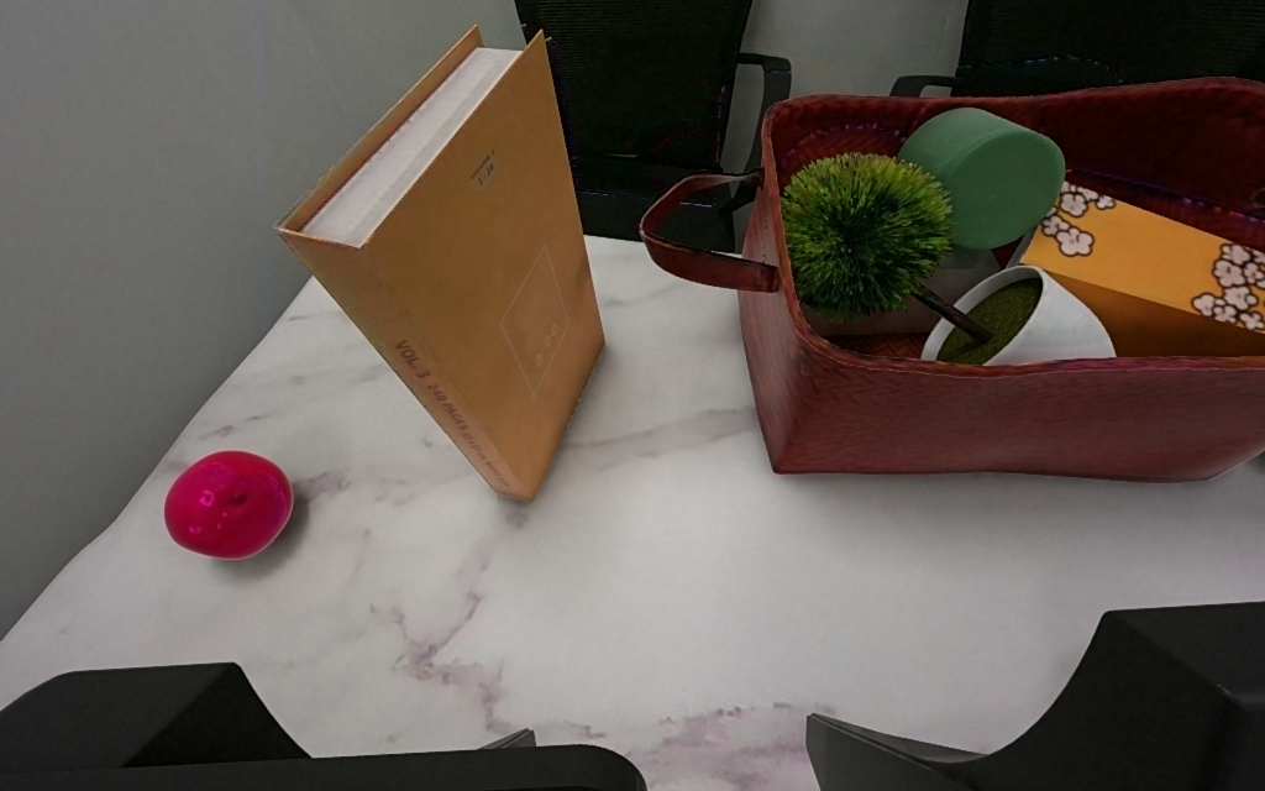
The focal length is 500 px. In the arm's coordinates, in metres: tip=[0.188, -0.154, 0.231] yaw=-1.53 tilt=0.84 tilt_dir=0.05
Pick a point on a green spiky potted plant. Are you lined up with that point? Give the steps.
Green spiky potted plant: pixel (840, 204)
Spot straight below the gripper: (672, 721)
Error right in the picture ~ 0.130 m
Error up in the picture ~ 0.269 m
Picture right, in the arm's axes = (cos(yaw), sin(yaw)) = (cos(-1.53), sin(-1.53)) = (0.041, -0.999)
Picture up, in the arm's axes = (-sin(yaw), cos(yaw)) = (0.999, 0.041)
Move = error right * picture right + error up * picture up = 0.130 * (0.041, -0.999) + 0.269 * (0.999, 0.041) = (0.274, -0.119) m
Goal = tip + move = (0.188, -0.154) + (0.274, -0.119) = (0.462, -0.273) m
Distance to move = sqrt(0.274**2 + (-0.119)**2) = 0.299 m
Lined up (within 0.02 m)? 0.299 >= 0.02, so no
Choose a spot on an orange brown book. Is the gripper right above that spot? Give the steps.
Orange brown book: pixel (507, 375)
Spot straight below the gripper: (672, 721)
Error right in the picture ~ -0.085 m
Error up in the picture ~ 0.185 m
Picture right, in the arm's axes = (cos(yaw), sin(yaw)) = (cos(-1.53), sin(-1.53)) = (0.041, -0.999)
Picture up, in the arm's axes = (-sin(yaw), cos(yaw)) = (0.999, 0.041)
Move = error right * picture right + error up * picture up = -0.085 * (0.041, -0.999) + 0.185 * (0.999, 0.041) = (0.181, 0.092) m
Goal = tip + move = (0.188, -0.154) + (0.181, 0.092) = (0.369, -0.062) m
Distance to move = sqrt(0.181**2 + 0.092**2) = 0.203 m
Lined up (within 0.02 m)? 0.203 >= 0.02, so no
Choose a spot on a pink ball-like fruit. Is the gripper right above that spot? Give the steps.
Pink ball-like fruit: pixel (256, 509)
Spot straight below the gripper: (672, 721)
Error right in the picture ~ -0.285 m
Error up in the picture ~ 0.141 m
Picture right, in the arm's axes = (cos(yaw), sin(yaw)) = (cos(-1.53), sin(-1.53)) = (0.041, -0.999)
Picture up, in the arm's axes = (-sin(yaw), cos(yaw)) = (0.999, 0.041)
Move = error right * picture right + error up * picture up = -0.285 * (0.041, -0.999) + 0.141 * (0.999, 0.041) = (0.129, 0.290) m
Goal = tip + move = (0.188, -0.154) + (0.129, 0.290) = (0.317, 0.136) m
Distance to move = sqrt(0.129**2 + 0.290**2) = 0.317 m
Lined up (within 0.02 m)? 0.317 >= 0.02, so no
